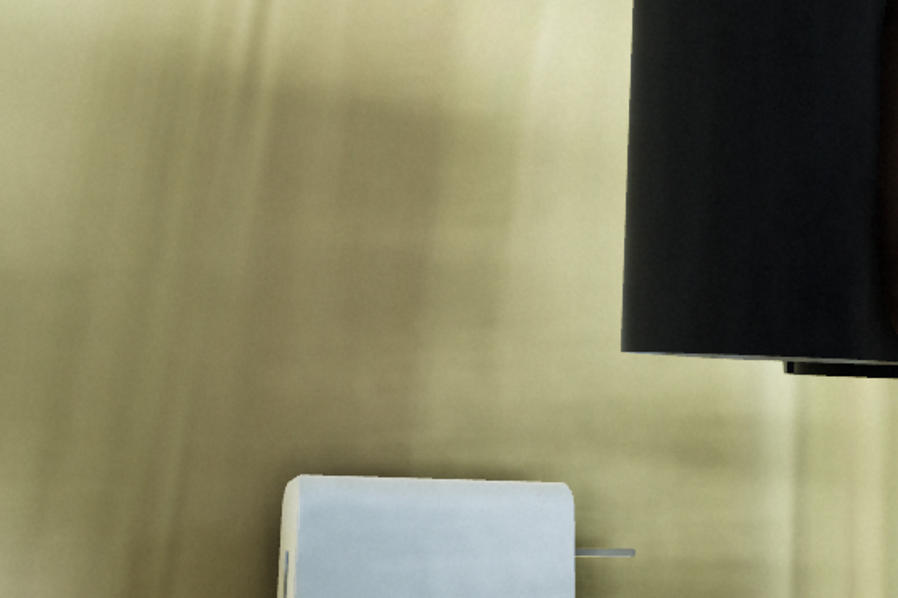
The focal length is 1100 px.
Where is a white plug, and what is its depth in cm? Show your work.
Position in the image: (435, 556)
Edge pixels: (277, 594), (574, 594)
Apparent size = 574 - 277 = 297 px
Actual size: about 4.8 cm
Distance = focal length * actual size / apparent size = 1100 * 4.8 / 297 = 17.8 cm
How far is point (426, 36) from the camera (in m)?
0.22
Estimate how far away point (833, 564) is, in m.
0.23
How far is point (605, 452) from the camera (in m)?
0.21
